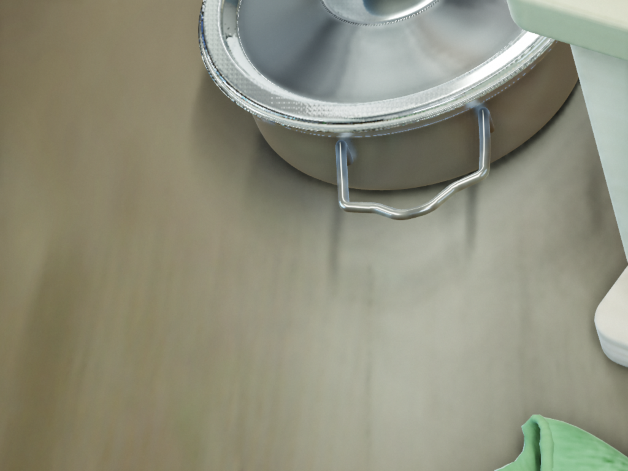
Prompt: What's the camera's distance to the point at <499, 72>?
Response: Roughly 46 centimetres

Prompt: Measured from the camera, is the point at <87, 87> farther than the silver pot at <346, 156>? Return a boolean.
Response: True

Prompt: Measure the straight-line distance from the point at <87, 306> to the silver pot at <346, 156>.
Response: Roughly 8 centimetres

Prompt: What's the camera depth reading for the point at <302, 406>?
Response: Roughly 46 centimetres

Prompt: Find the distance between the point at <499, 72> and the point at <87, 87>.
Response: Roughly 14 centimetres

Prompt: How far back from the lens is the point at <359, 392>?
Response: Roughly 45 centimetres

